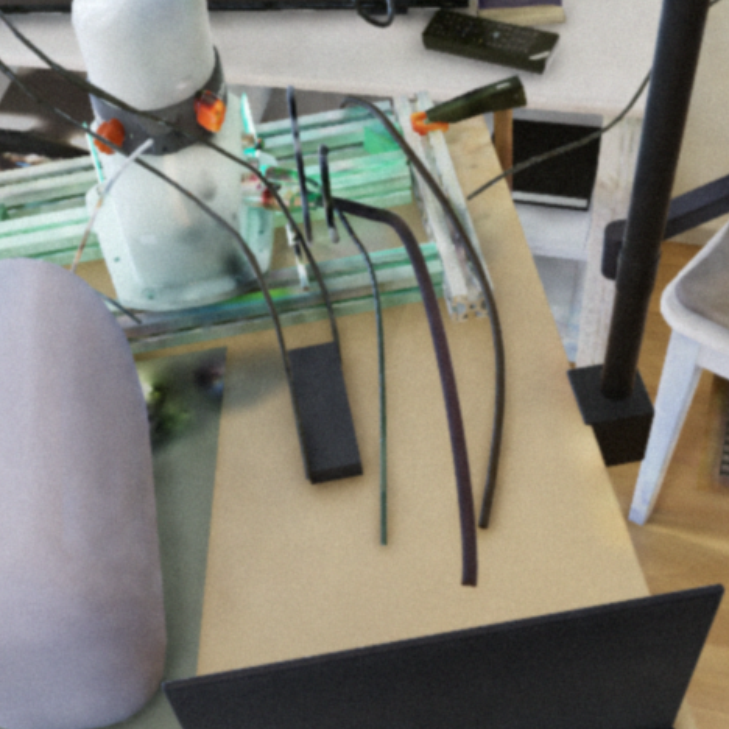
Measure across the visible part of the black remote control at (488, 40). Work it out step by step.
Actual size ~ 16.4 cm
Edge pixels: (425, 26), (554, 55)
Apparent size = sqrt((554 - 425)**2 + (55 - 26)**2) = 132 px
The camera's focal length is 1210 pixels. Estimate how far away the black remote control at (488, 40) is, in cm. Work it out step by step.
Distance from the camera = focal length * actual size / apparent size = 1210 * 16.4 / 132 = 150.3 cm
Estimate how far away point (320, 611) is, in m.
0.934
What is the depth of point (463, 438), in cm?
97.4
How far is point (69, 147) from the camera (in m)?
1.862
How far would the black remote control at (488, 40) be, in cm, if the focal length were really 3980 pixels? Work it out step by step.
Distance from the camera = focal length * actual size / apparent size = 3980 * 16.4 / 132 = 494.5 cm
